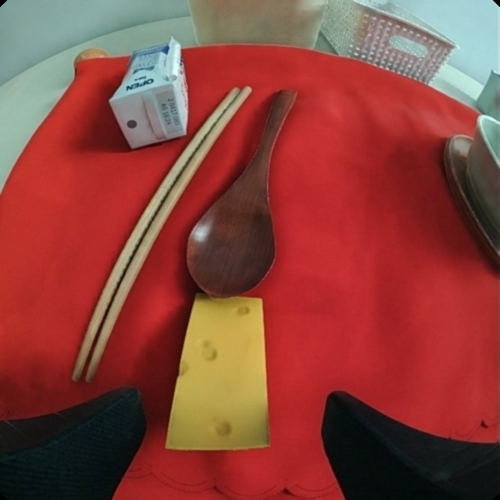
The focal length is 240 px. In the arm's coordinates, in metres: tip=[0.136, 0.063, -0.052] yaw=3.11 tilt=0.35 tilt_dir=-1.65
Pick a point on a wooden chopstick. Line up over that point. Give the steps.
Wooden chopstick: pixel (145, 219)
Spot straight below the gripper: (234, 399)
Gap right in the picture ≈ -0.051 m
Gap up in the picture ≈ 0.090 m
Picture right, in the arm's axes = (cos(yaw), sin(yaw)) = (cos(3.11), sin(3.11)) = (-1.000, 0.032)
Picture up, in the arm's axes = (-sin(yaw), cos(yaw)) = (-0.032, -1.000)
Move = gap right · picture right + gap up · picture up = -0.051 · (-1.000, 0.032) + 0.090 · (-0.032, -1.000) = (0.048, -0.092) m
Target = tip + move = (0.136, 0.063) + (0.048, -0.092) = (0.184, -0.029) m
Length of the move = √(0.048² + (-0.092)²) = 0.104 m
Already lined up (within 0.02 m)? 0.104 ≥ 0.02, so no
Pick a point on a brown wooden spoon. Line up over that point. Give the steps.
Brown wooden spoon: pixel (219, 237)
Spot straight below the gripper: (234, 399)
Gap right in the picture ≈ -0.009 m
Gap up in the picture ≈ 0.080 m
Picture right, in the arm's axes = (cos(yaw), sin(yaw)) = (cos(3.11), sin(3.11)) = (-1.000, 0.032)
Picture up, in the arm's axes = (-sin(yaw), cos(yaw)) = (-0.032, -1.000)
Move = gap right · picture right + gap up · picture up = -0.009 · (-1.000, 0.032) + 0.080 · (-0.032, -1.000) = (0.006, -0.080) m
Target = tip + move = (0.136, 0.063) + (0.006, -0.080) = (0.142, -0.017) m
Length of the move = √(0.006² + (-0.080)²) = 0.080 m
Already lined up (within 0.02 m)? 0.080 ≥ 0.02, so no
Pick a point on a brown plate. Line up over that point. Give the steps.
Brown plate: pixel (489, 244)
Spot straight below the gripper: (234, 399)
Gap right in the picture ≈ 0.183 m
Gap up in the picture ≈ 0.074 m
Picture right, in the arm's axes = (cos(yaw), sin(yaw)) = (cos(3.11), sin(3.11)) = (-1.000, 0.032)
Picture up, in the arm's axes = (-sin(yaw), cos(yaw)) = (-0.032, -1.000)
Move = gap right · picture right + gap up · picture up = 0.183 · (-1.000, 0.032) + 0.074 · (-0.032, -1.000) = (-0.185, -0.068) m
Target = tip + move = (0.136, 0.063) + (-0.185, -0.068) = (-0.049, -0.005) m
Length of the move = √((-0.185)² + (-0.068)²) = 0.197 m
Already lined up (within 0.02 m)? 0.197 ≥ 0.02, so no
